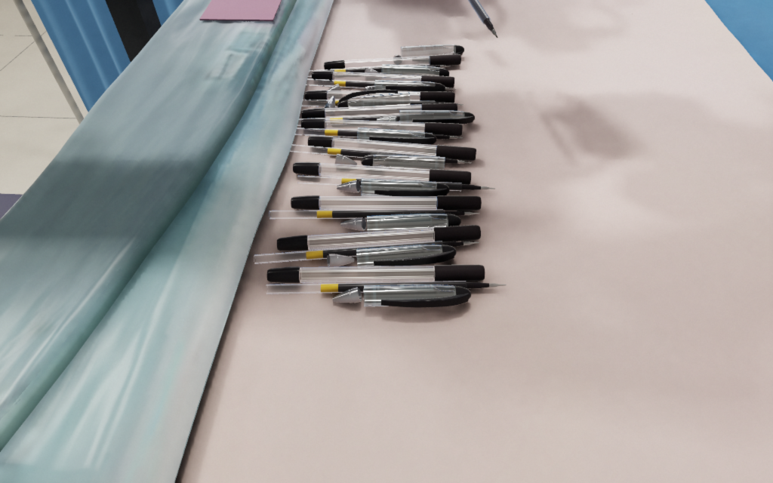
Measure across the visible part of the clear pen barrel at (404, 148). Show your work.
True span: about 12.4 cm
Endpoints: (308, 140), (476, 154)
Span in pixels = sqrt((476 - 308)^2 + (154 - 140)^2) = 169 px
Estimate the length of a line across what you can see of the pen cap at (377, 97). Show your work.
True span: about 5.6 cm
Endpoints: (340, 99), (409, 96)
Span in pixels = sqrt((409 - 340)^2 + (99 - 96)^2) = 69 px
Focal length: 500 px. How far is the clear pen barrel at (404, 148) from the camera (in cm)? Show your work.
Depth = focal length * true span / span in pixels = 500 * 12.4 / 169 = 36.7 cm
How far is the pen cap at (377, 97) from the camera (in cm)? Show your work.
Depth = focal length * true span / span in pixels = 500 * 5.6 / 69 = 40.6 cm
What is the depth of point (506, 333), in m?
0.270
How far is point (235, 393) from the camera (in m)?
0.248
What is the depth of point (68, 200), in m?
0.284
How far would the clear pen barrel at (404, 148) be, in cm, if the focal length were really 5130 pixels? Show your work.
Depth = focal length * true span / span in pixels = 5130 * 12.4 / 169 = 376.4 cm
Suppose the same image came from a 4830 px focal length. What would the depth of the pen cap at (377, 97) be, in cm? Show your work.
Depth = focal length * true span / span in pixels = 4830 * 5.6 / 69 = 392.0 cm
